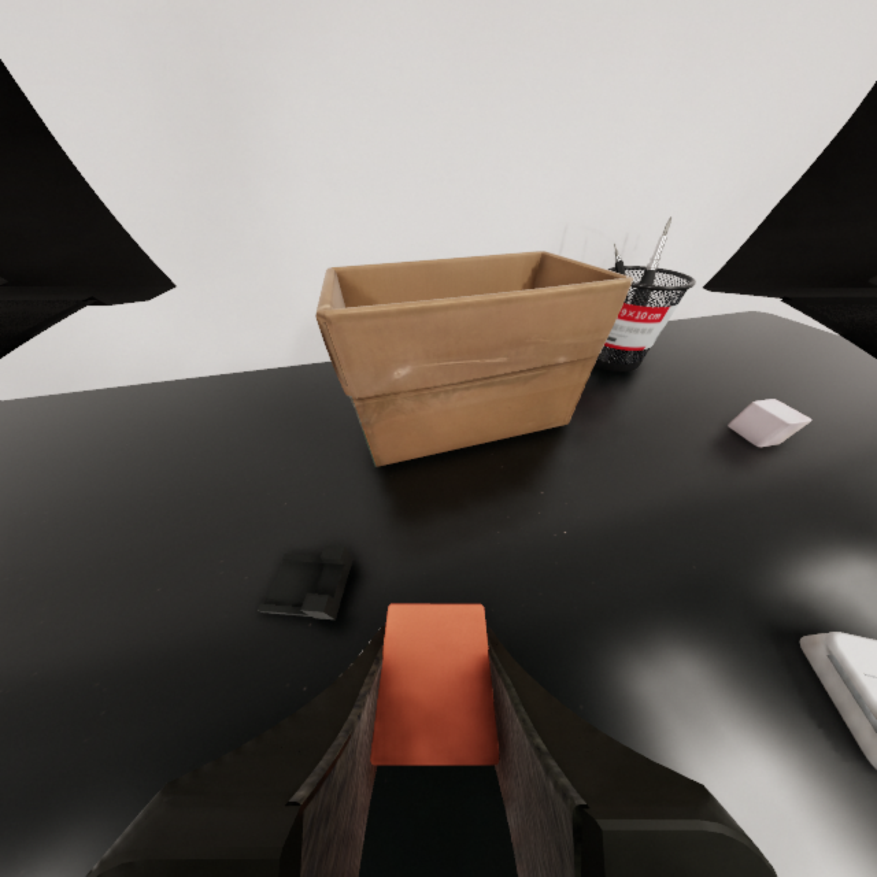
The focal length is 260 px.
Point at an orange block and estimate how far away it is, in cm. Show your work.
Position in the image: (430, 699)
Edges: (379, 684), (491, 684)
Size in pixels = 491 - 379 = 112 px
Real size ≈ 3.3 cm
Depth = focal length · real size / size in pixels = 260 · 3.3 / 112 = 7.7 cm
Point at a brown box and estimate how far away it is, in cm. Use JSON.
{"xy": [406, 324], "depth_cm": 13.7}
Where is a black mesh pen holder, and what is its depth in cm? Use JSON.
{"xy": [633, 319], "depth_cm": 29.1}
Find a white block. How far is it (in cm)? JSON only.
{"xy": [759, 429], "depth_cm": 23.7}
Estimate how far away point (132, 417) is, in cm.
28.0
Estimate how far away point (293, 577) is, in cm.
16.4
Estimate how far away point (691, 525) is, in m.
0.19
